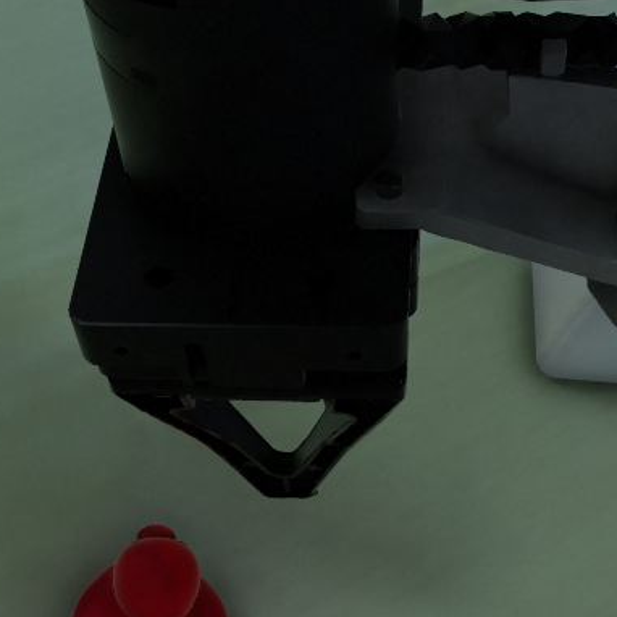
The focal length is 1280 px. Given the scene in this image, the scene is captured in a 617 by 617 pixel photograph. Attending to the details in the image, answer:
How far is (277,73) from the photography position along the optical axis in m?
0.220

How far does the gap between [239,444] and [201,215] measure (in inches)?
3.01

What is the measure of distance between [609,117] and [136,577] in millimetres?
191

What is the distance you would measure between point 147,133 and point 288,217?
31mm

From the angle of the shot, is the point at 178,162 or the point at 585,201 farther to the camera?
the point at 585,201

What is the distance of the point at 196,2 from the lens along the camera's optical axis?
0.684ft

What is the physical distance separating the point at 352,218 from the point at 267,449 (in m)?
0.086

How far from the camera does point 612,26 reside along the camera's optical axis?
0.807ft

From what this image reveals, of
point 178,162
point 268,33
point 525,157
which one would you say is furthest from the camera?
point 525,157

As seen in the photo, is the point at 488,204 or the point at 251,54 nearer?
the point at 251,54

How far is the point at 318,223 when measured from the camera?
25.0 centimetres

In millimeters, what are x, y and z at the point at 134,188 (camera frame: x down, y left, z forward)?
(-24, 35, 259)

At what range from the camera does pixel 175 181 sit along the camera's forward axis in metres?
0.243

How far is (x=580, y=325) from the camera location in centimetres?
44.7

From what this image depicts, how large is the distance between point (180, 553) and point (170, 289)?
0.482 ft

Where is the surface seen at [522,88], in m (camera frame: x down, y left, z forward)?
(-0.041, -0.040, 0.250)

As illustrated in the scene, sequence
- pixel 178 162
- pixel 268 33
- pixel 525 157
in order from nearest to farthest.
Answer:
pixel 268 33 < pixel 178 162 < pixel 525 157

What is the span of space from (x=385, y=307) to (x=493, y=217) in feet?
0.101

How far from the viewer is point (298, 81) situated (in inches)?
8.78

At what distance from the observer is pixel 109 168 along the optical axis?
0.872 ft

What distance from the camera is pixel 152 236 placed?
25.2cm

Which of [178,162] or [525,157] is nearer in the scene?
[178,162]

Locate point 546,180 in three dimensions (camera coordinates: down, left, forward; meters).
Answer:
(-0.026, -0.048, 0.265)
